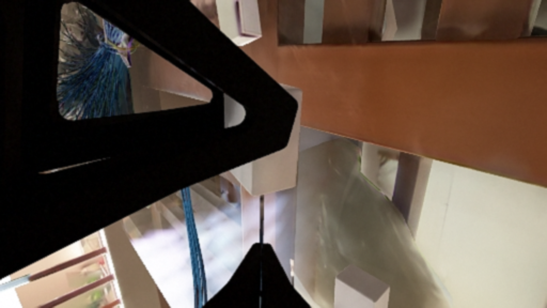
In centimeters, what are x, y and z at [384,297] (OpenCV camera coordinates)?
(5.8, 7.6, 14.4)

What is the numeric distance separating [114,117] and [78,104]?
15.04 inches

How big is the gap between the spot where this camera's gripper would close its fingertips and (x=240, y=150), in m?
0.059

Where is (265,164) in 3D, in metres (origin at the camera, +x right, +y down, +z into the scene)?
(-0.002, 0.003, 0.082)

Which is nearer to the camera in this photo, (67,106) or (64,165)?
(64,165)

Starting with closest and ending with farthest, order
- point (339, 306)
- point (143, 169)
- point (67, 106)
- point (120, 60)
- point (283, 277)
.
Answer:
point (143, 169) → point (283, 277) → point (339, 306) → point (120, 60) → point (67, 106)

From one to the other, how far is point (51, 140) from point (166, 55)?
40 millimetres

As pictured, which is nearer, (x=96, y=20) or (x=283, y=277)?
(x=283, y=277)

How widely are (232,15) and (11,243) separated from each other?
166 mm

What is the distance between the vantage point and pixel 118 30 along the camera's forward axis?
316 mm

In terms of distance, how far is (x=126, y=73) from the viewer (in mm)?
370

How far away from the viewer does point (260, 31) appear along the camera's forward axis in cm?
17.8

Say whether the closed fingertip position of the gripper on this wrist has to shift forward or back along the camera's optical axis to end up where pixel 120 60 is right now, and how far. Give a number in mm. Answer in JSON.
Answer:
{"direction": "forward", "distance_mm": 243}

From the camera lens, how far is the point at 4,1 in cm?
3.7

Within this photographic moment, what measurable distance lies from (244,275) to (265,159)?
3.4 cm

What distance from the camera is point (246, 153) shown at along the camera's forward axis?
7.1 centimetres

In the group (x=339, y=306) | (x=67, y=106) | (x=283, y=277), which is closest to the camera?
(x=283, y=277)

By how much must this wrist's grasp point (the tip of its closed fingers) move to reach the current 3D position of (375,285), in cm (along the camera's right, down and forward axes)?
(6.0, 2.9, 3.6)

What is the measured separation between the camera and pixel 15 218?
1.62 inches

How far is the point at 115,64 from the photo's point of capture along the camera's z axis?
14.15 inches

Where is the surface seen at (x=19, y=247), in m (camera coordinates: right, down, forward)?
(-0.040, 0.015, 0.043)

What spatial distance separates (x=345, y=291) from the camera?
0.151 meters

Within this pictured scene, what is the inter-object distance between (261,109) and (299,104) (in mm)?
16

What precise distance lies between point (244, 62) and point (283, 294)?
0.057 metres

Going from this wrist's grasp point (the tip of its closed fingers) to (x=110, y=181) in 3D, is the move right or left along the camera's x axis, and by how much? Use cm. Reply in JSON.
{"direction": "left", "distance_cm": 2.5}

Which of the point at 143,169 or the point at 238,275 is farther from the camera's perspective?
the point at 238,275

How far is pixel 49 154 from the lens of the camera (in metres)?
0.078
